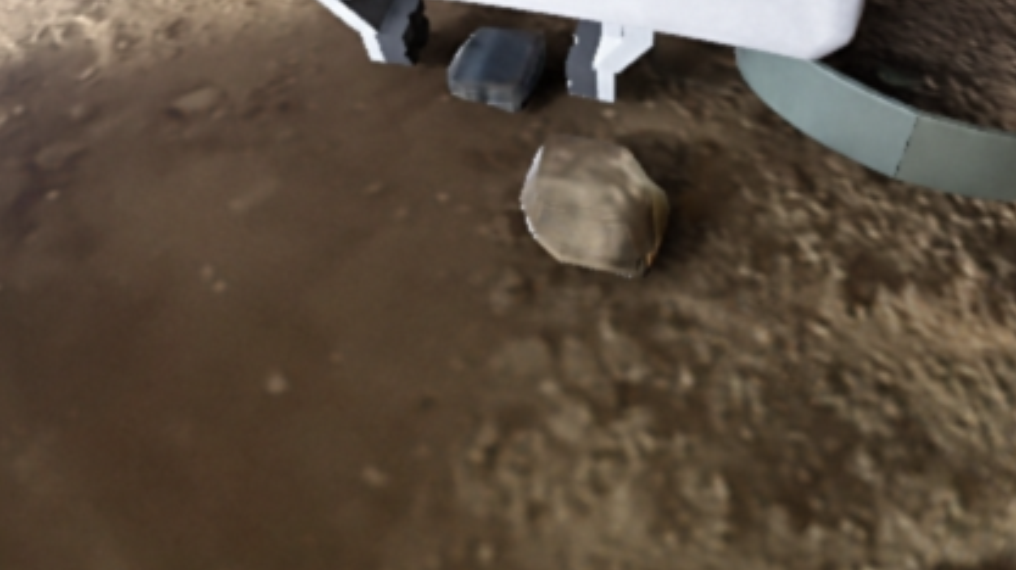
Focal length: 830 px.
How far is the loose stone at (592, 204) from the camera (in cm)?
21.3
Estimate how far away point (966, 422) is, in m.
0.16
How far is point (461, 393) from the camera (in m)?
0.18
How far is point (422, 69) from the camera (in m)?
0.27
